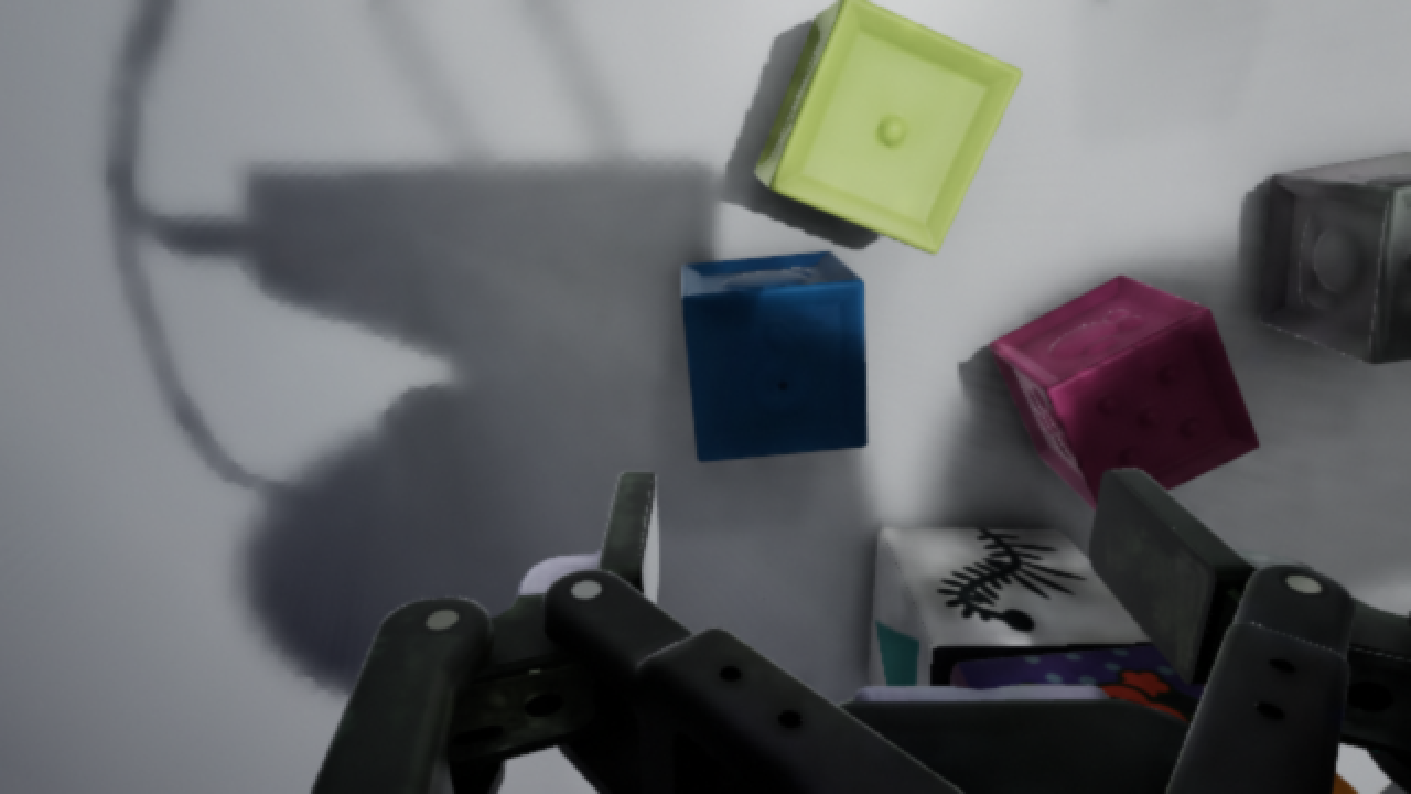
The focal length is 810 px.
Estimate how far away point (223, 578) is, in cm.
32.5
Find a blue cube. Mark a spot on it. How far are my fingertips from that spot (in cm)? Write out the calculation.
Where the fingertips would meet: at (863, 481), depth: about 17.1 cm
Blue cube: at (746, 400), depth: about 25.3 cm
Forward = object depth - fingertip depth = 25.3 - 17.1 = 8.2 cm
Right of the fingertips: about -2.0 cm
Down from the fingertips: about -1.7 cm
Straight-line distance = sqrt(forward^2 + right^2 + down^2) = sqrt(8.2^2 + (-2.0)^2 + (-1.7)^2) = 8.6 cm
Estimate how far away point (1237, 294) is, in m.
0.30
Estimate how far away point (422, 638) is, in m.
0.10
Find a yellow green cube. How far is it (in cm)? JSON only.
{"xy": [933, 100], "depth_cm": 22.6}
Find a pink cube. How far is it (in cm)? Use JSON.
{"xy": [1076, 380], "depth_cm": 25.2}
